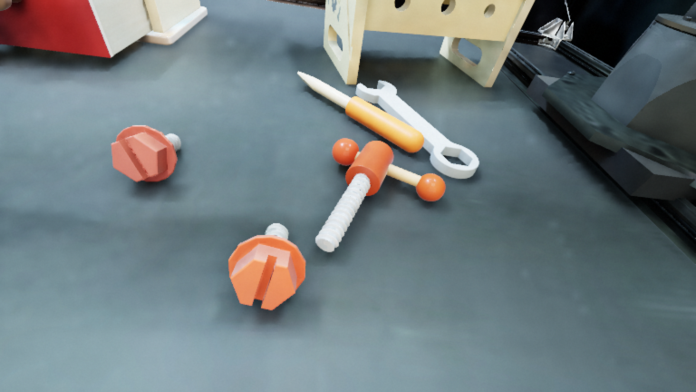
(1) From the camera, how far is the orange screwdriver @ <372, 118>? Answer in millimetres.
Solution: 255 mm.
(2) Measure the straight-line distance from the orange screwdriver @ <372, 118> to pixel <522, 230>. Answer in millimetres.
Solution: 144 mm.
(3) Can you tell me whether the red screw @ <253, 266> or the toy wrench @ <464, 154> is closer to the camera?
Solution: The red screw.
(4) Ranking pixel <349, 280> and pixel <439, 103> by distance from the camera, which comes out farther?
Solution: Pixel <439, 103>.
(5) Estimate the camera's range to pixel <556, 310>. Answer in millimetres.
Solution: 159 mm.
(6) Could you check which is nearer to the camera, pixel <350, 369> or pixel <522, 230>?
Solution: Pixel <350, 369>.
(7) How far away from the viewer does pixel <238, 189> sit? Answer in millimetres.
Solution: 191 mm.
